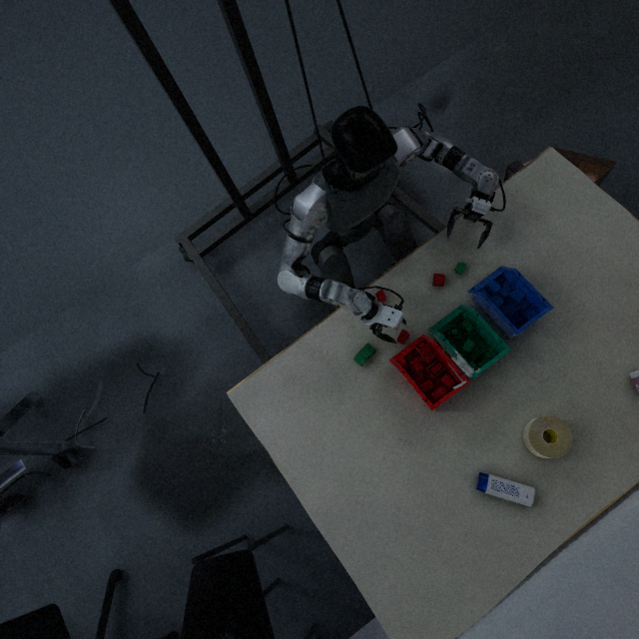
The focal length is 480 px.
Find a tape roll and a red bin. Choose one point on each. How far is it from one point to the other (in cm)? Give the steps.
Tape roll: at (530, 431), depth ≈ 117.1 cm
Red bin: at (394, 361), depth ≈ 126.6 cm
Gap across the image ≈ 35.3 cm
Depth gap = 126.6 - 117.1 = 9.5 cm
Distance = √(gap across the image² + depth gap²) = √(35.3² + 9.5²) = 36.6 cm
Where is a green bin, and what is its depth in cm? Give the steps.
Pixel: (489, 337)
Edge pixels: (447, 314), (490, 365)
Size in pixels = √((490 - 447)² + (365 - 314)²) = 67 px
Physical size ≈ 18.0 cm
Depth = focal length × physical size / size in pixels = 480 × 18.0 / 67 = 129.0 cm
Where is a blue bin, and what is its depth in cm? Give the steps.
Pixel: (519, 280)
Edge pixels: (489, 316), (530, 283)
Size in pixels = √((530 - 489)² + (316 - 283)²) = 53 px
Physical size ≈ 13.4 cm
Depth = focal length × physical size / size in pixels = 480 × 13.4 / 53 = 121.4 cm
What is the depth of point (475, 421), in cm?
124.6
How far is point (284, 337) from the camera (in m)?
2.20
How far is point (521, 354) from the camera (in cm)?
127.6
